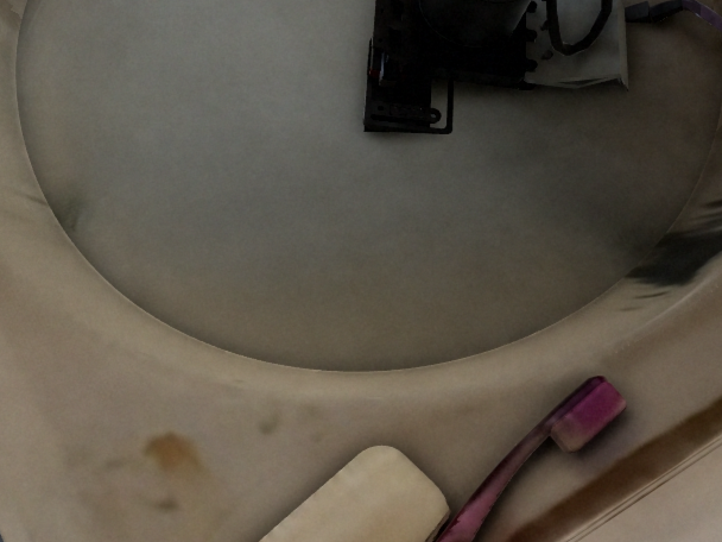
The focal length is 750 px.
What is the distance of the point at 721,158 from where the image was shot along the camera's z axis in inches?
16.23

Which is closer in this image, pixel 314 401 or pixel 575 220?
pixel 314 401

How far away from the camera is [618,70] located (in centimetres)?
42.4

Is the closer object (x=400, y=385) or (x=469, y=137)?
(x=400, y=385)

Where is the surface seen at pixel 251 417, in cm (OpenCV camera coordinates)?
(-4.5, 6.0, 30.2)

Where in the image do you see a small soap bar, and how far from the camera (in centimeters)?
[315, 541], 27.2 centimeters

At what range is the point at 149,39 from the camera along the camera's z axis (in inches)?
17.76

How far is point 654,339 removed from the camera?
1.033ft

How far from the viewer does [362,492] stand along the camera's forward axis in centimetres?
27.9

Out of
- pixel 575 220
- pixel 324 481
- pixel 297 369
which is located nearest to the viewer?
pixel 324 481

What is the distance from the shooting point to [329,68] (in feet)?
1.455

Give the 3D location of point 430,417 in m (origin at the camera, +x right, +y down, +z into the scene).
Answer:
(0.027, 0.059, 0.302)

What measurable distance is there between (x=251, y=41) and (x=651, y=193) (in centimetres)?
24.2

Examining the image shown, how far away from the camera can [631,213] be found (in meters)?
0.412

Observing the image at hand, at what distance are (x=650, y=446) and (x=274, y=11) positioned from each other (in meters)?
0.323

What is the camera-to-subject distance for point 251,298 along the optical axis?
15.49 inches

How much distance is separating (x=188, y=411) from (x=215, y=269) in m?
0.113

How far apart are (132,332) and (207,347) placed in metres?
0.044
